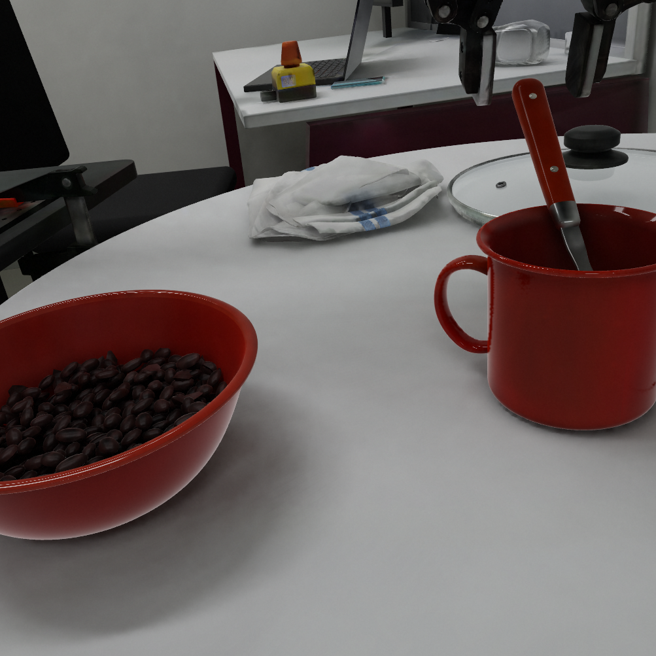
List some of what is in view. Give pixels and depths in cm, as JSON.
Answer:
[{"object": "white towel", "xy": [384, 199], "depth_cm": 62.7}, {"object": "swivel chair", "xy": [15, 94], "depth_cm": 169.5}, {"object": "red cup", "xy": [590, 351], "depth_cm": 29.8}, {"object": "spoon", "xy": [536, 108], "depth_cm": 37.2}]

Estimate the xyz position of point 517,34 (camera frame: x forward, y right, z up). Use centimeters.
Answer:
(136.1, 37.6, 58.4)

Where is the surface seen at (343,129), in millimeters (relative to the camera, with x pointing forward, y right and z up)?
(1278, 28, 373)

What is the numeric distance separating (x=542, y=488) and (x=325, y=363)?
14.7 centimetres

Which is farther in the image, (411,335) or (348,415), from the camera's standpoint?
(411,335)

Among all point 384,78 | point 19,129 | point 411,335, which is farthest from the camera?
point 19,129

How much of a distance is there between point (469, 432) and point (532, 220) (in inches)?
4.47

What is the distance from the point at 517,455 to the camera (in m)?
0.310

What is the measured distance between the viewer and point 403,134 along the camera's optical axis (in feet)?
4.278

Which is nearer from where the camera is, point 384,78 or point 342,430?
point 342,430

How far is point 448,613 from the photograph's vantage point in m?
0.239

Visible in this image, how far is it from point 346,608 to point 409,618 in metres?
0.022

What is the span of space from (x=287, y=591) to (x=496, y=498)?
0.094 m

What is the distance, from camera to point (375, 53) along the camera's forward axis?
1.916 meters

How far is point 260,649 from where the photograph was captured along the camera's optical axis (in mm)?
232

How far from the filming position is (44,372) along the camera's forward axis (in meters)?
0.360

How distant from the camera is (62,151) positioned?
1907mm

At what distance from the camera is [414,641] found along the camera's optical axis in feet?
0.755
